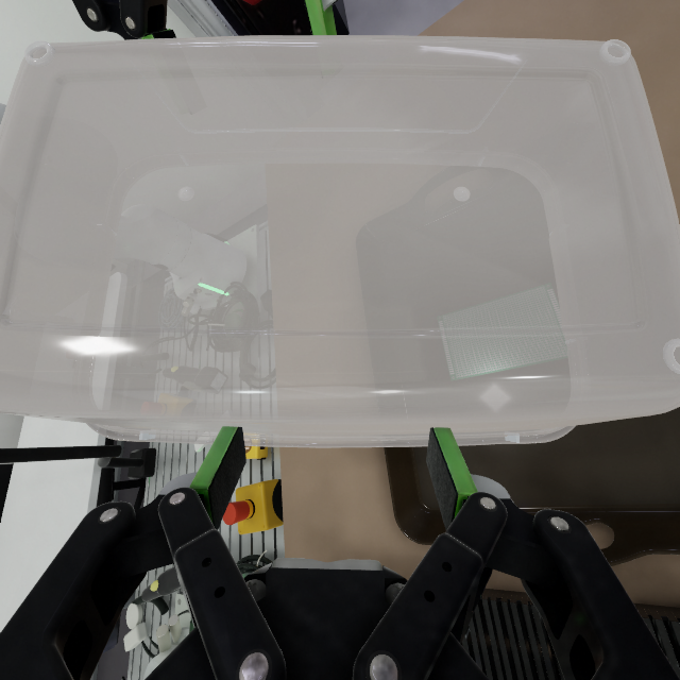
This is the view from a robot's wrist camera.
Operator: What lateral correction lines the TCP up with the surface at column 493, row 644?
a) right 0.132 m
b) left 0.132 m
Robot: a
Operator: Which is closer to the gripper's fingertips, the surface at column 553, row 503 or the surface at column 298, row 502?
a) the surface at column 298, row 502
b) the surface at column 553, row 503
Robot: b
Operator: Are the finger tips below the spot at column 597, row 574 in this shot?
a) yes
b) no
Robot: b
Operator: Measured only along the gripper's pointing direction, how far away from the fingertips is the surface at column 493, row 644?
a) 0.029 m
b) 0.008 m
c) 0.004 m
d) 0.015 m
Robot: a
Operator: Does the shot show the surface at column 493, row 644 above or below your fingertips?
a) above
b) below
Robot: b
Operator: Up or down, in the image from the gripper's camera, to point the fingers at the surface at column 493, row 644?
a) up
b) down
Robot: b
